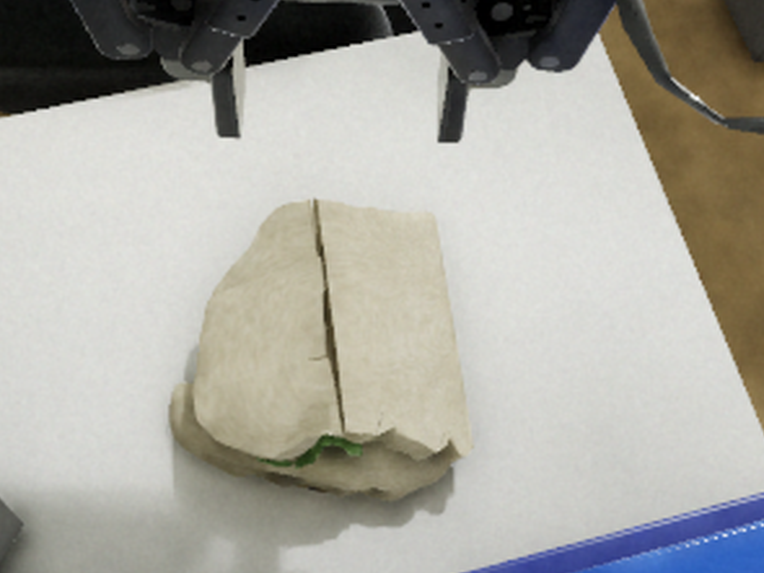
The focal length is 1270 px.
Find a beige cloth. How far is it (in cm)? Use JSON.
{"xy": [332, 327], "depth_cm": 46.5}
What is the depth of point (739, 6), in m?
1.435
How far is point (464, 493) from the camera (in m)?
0.491
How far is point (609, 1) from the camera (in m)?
0.305
